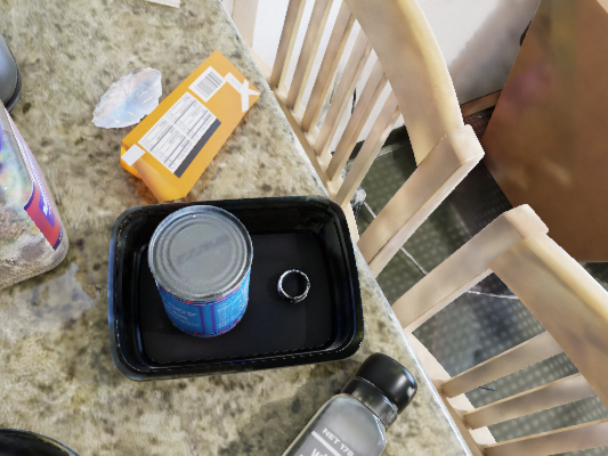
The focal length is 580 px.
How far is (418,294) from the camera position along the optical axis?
667 mm

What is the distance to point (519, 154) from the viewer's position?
158.5 centimetres

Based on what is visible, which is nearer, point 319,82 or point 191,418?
point 191,418

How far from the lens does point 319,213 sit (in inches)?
21.24

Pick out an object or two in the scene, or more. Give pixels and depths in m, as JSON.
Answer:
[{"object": "orange packet", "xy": [159, 156], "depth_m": 0.535}, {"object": "wooden chair", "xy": [382, 31], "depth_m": 0.633}, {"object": "clear jar", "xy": [8, 214], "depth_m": 0.411}, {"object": "blue container", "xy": [211, 303], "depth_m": 0.419}]

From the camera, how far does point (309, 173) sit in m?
0.593

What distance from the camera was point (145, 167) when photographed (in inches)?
20.75

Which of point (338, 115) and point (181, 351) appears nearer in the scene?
point (181, 351)

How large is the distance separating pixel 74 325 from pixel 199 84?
25.0 centimetres

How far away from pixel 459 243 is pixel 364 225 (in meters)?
0.276

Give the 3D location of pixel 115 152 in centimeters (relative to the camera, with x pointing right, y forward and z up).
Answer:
(-18.6, 57.5, 7.5)

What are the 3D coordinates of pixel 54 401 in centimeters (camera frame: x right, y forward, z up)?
(-20.4, 47.6, -14.2)

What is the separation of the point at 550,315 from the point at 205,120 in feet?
1.213

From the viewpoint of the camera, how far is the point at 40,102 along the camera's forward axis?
0.588 m

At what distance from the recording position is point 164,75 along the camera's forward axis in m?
0.619

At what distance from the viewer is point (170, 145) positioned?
542 millimetres

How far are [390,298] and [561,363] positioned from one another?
0.483 m

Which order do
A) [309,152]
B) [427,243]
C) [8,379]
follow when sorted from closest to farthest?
[8,379]
[309,152]
[427,243]
